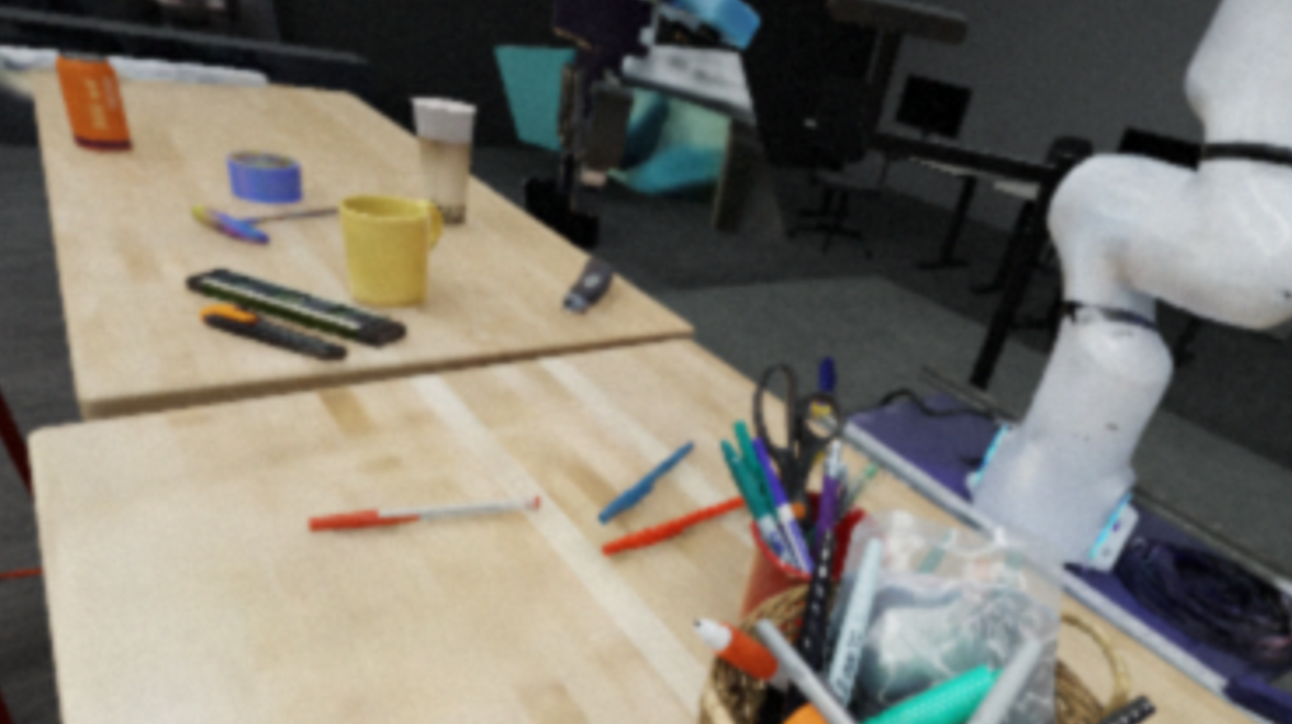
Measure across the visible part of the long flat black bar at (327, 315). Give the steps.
Real span ≈ 22.5 cm
Endpoints: (196, 276), (402, 338)
Apparent span = √((402 − 196)² + (338 − 276)²) = 215 px
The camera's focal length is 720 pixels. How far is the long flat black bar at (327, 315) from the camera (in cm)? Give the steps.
Distance = focal length × real span ÷ apparent span = 720 × 22.5 ÷ 215 = 75.3 cm
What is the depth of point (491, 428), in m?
0.629
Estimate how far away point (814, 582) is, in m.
0.335
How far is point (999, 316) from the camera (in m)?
1.132
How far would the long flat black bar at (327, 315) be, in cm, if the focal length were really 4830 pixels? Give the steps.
Distance = focal length × real span ÷ apparent span = 4830 × 22.5 ÷ 215 = 505.5 cm
